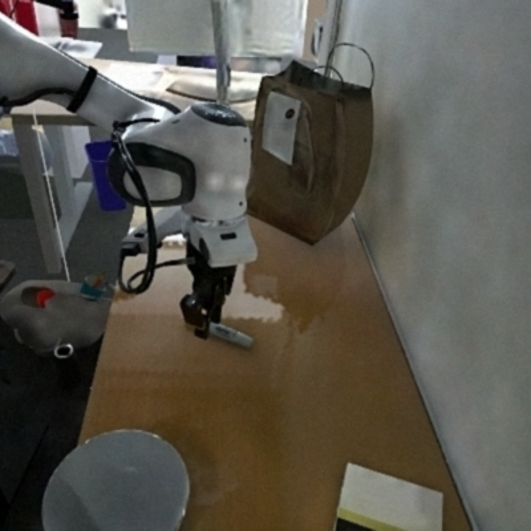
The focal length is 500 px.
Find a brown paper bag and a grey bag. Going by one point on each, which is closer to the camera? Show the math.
Brown paper bag: pixel (311, 113), depth: about 109.8 cm
Grey bag: pixel (80, 311), depth: about 190.2 cm
Depths: 109.8 < 190.2
Closer: brown paper bag
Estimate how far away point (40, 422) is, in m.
1.619
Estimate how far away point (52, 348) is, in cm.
181.0
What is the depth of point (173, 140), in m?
0.596
